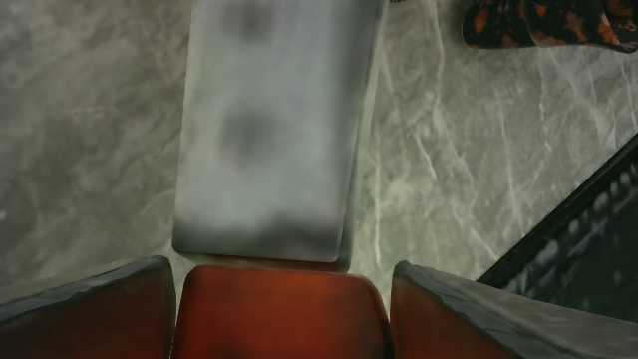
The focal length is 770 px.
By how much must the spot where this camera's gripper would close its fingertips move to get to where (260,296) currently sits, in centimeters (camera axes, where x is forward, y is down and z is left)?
(0.2, 0.6, 0.3)

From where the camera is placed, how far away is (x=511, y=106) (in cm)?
32.1

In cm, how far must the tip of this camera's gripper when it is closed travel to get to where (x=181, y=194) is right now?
2.0

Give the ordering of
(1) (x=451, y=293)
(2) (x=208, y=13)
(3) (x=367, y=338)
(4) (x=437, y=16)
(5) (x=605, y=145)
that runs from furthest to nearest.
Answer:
1. (5) (x=605, y=145)
2. (4) (x=437, y=16)
3. (2) (x=208, y=13)
4. (3) (x=367, y=338)
5. (1) (x=451, y=293)

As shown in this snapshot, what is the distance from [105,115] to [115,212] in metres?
0.03

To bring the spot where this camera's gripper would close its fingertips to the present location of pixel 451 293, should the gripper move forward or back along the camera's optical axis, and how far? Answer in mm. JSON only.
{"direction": "back", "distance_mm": 30}

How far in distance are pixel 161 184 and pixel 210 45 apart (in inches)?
4.82

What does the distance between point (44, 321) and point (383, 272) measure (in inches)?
8.81

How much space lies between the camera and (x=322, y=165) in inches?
4.49

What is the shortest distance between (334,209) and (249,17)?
0.117 ft

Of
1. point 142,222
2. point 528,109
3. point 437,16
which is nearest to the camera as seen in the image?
point 142,222

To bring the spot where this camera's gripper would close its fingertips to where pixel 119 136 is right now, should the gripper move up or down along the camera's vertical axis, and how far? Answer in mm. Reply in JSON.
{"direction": "up", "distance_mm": 23}

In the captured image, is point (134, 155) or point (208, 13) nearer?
point (208, 13)

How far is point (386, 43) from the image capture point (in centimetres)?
29.0

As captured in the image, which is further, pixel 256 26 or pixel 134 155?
pixel 134 155

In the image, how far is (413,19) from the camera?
29.7 centimetres

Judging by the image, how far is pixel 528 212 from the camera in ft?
1.05

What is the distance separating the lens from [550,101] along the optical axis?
33.4cm

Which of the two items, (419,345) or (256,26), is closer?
(419,345)

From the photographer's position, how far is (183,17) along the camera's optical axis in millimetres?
248

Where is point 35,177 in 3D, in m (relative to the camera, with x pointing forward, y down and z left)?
(0.220, -0.001, 0.081)

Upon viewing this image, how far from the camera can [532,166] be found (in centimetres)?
32.5

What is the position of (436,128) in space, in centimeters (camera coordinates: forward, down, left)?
(29.9, -2.0, -4.6)

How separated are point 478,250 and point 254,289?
21.0 cm

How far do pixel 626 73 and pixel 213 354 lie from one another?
0.31 m

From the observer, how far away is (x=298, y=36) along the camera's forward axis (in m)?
0.12

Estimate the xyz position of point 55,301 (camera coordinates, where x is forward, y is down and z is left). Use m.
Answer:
(0.066, 0.011, 0.023)
